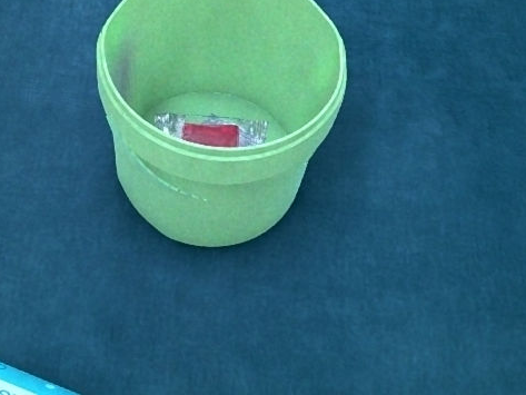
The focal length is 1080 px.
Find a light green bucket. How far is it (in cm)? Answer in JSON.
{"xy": [269, 25], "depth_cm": 67.8}
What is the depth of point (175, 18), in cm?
67.8
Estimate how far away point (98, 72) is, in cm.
61.2
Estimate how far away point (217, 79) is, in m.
0.73
